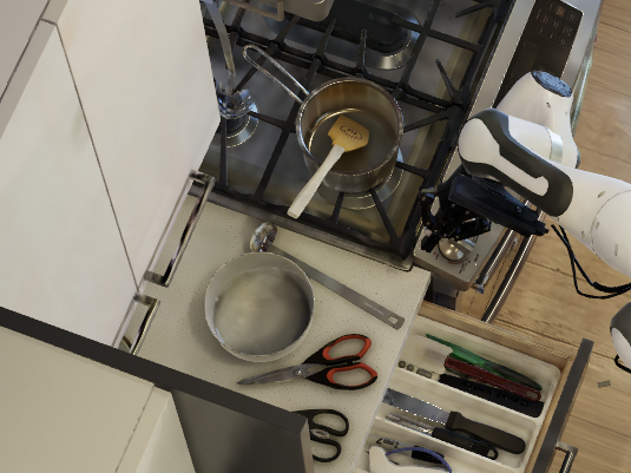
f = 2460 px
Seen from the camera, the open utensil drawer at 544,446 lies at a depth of 3.89 m.
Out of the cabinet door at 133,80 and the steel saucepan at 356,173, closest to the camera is the cabinet door.
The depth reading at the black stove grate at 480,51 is 4.05 m.
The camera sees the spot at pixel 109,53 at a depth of 2.86 m.
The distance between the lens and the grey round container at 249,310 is 3.94 m.
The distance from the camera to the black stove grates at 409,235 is 3.94 m.
